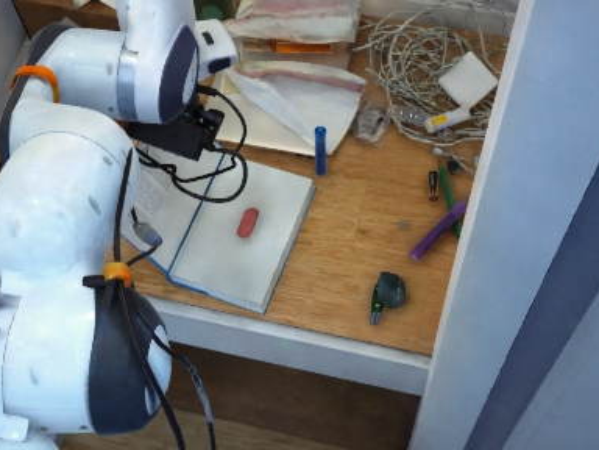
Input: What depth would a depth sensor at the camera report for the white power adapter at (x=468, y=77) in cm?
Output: 147
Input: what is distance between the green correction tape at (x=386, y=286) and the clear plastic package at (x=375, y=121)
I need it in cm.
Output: 31
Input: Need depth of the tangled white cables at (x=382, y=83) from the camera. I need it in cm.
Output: 150
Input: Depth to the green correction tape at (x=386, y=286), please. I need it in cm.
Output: 134
